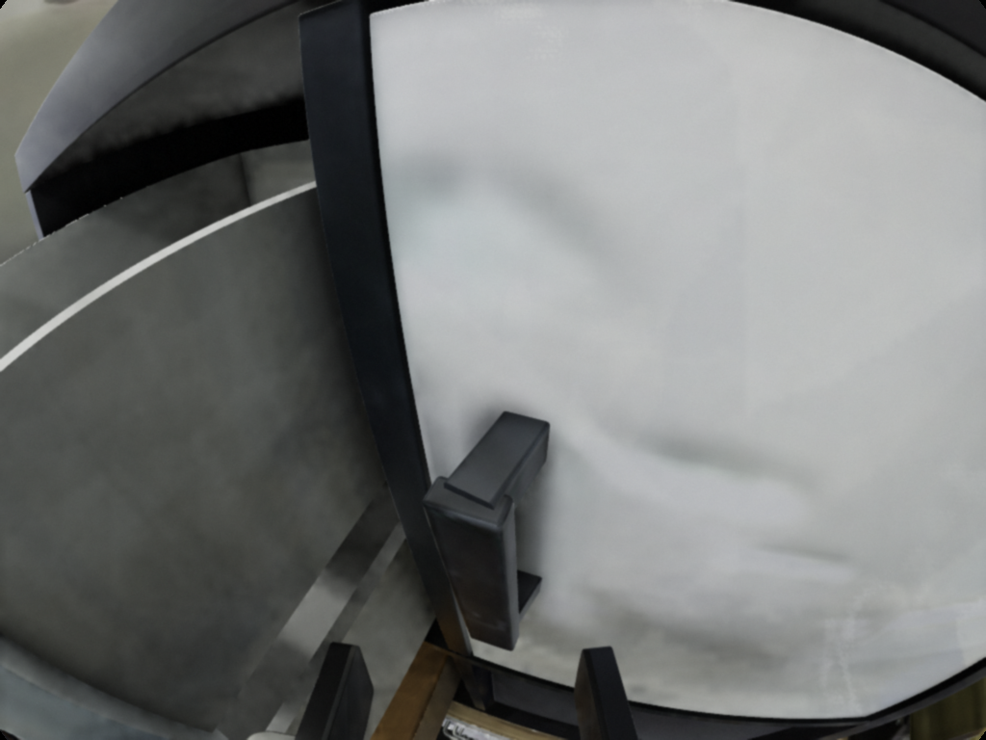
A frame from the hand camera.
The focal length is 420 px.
What's the remaining forward stroke to the spot at 324,611?
14.3 cm
In a straight line, how far is the spot at 475,220 from the fingertips?
10.0 cm
Homework: in the wrist camera image, how far above or below the gripper axis is the spot at 531,373?
7.0 cm up
The spot at 531,373 left of the gripper?
no
How far do I shift left or right to line up with the spot at 324,611?
12.0 cm to the left
How far must the jaws travel forward to reach the level of the spot at 531,373?
1.6 cm
